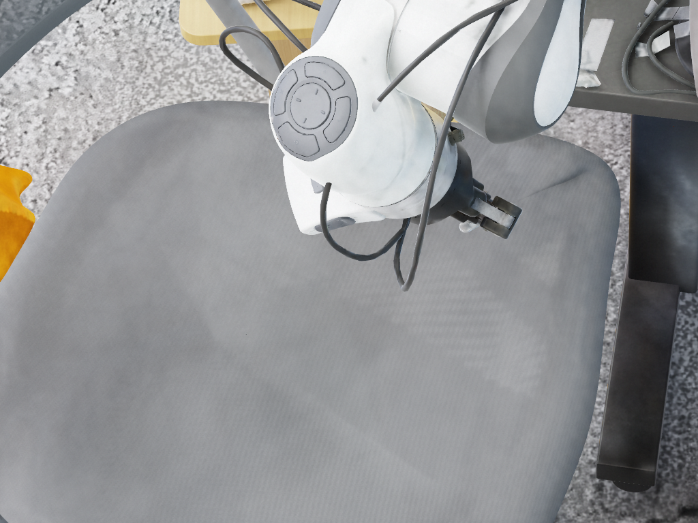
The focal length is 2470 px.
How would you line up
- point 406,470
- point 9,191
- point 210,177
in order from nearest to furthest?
point 9,191, point 406,470, point 210,177

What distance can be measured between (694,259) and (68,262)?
91.1cm

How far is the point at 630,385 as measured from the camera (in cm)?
274.3

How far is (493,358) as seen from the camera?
79.36 inches

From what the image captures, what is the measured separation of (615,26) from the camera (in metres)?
2.188

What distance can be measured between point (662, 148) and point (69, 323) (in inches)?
31.80

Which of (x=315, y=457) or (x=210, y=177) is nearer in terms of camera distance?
(x=315, y=457)

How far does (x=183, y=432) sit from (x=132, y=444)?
42 millimetres

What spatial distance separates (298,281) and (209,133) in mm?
174

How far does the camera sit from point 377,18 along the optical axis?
67.48 inches

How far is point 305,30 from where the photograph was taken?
7.571 feet

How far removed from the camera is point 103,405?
2.014m

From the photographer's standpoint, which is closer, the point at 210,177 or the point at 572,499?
the point at 210,177

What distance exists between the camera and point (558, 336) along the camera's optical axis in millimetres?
2019

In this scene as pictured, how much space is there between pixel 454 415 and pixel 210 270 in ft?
0.820

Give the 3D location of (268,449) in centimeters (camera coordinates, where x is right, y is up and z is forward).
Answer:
(-6.4, -15.0, 197.4)

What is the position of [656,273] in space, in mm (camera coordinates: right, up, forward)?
(349, -14, 2807)

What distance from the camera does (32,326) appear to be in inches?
81.45

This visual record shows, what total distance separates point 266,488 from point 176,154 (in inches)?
13.60

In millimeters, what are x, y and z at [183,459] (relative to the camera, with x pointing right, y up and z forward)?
(-132, -158, 1973)

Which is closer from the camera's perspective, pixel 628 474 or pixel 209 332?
pixel 209 332

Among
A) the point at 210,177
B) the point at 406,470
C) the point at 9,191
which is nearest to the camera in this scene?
the point at 9,191

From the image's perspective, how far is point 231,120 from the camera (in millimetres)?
2150
